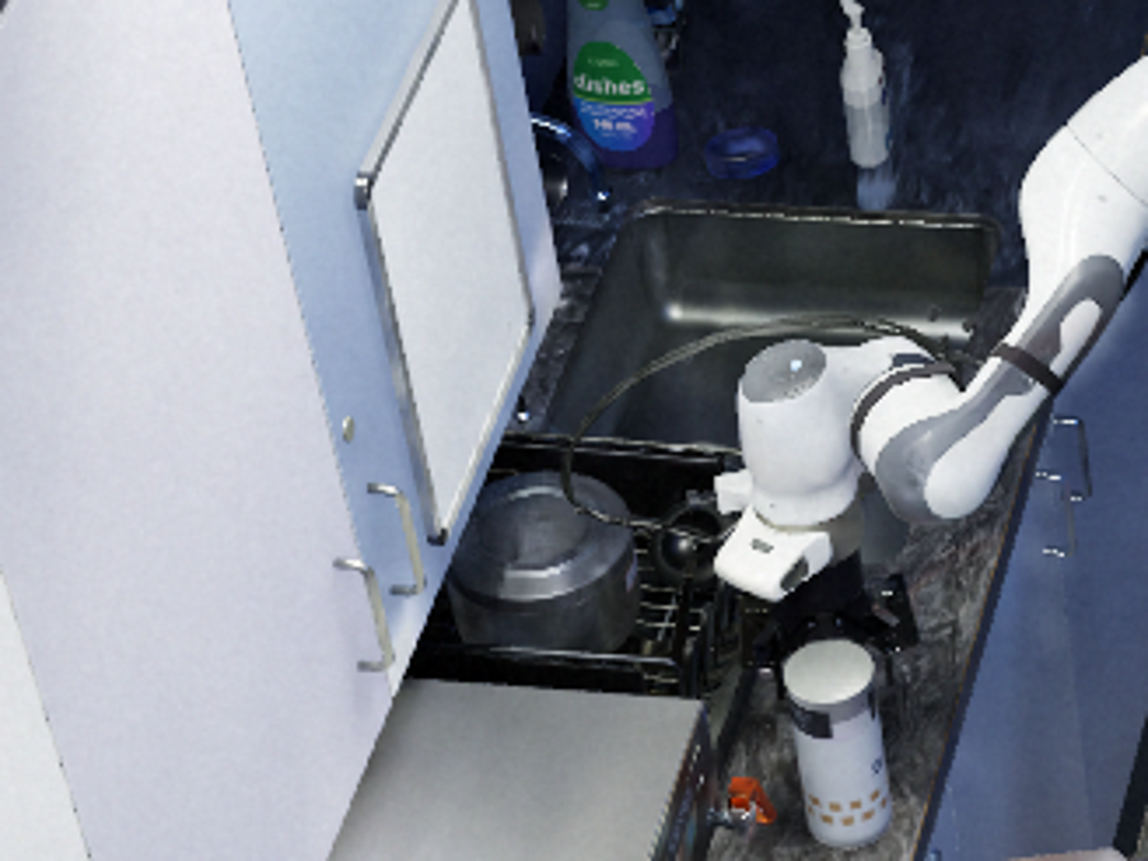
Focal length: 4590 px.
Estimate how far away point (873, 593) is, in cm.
379.8
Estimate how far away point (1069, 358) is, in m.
3.623
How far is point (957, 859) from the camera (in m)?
4.156
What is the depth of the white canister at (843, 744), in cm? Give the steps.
Actual size: about 7.1 cm
Endpoints: (798, 751), (881, 740)
Size in the image = sqrt((881 - 798)^2 + (751 - 740)^2) = 84 px
Depth = focal length * actual size / size in the image = 4590 * 7.1 / 84 = 388.0 cm
